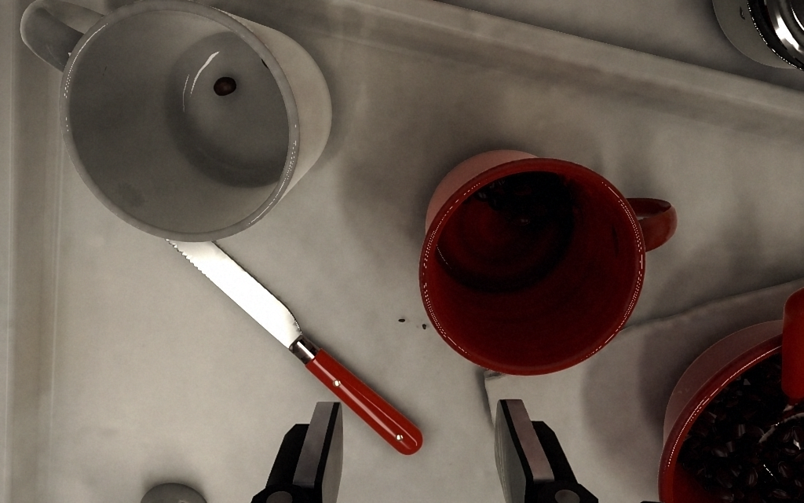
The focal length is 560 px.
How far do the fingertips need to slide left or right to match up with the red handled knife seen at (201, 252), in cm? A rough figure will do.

Left 11 cm

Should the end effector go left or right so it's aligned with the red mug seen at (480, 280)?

Right

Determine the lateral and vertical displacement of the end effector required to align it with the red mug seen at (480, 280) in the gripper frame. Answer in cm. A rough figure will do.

Right 4 cm; down 1 cm

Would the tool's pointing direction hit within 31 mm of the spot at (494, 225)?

No

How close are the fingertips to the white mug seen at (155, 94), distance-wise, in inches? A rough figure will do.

About 7 in

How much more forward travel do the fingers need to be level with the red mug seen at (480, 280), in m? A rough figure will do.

About 0.15 m

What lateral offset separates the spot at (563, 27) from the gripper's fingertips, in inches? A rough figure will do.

Right 3 in

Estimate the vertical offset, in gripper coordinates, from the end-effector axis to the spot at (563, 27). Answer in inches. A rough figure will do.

Up 5 in

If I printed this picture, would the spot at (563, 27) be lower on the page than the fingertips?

No

